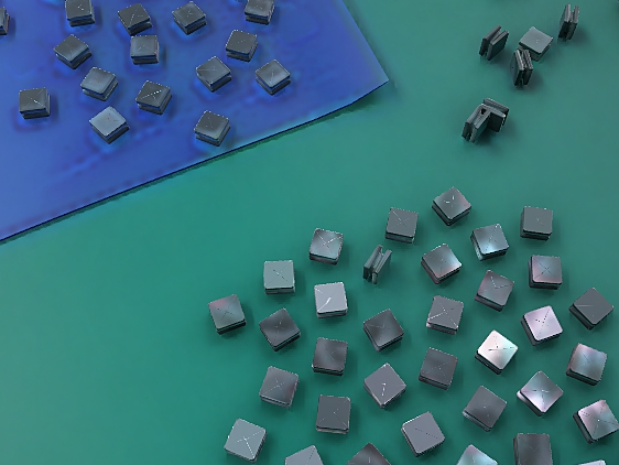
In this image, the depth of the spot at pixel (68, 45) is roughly 172 mm.
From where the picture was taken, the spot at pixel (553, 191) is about 157 mm away.
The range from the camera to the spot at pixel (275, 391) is 136 mm.
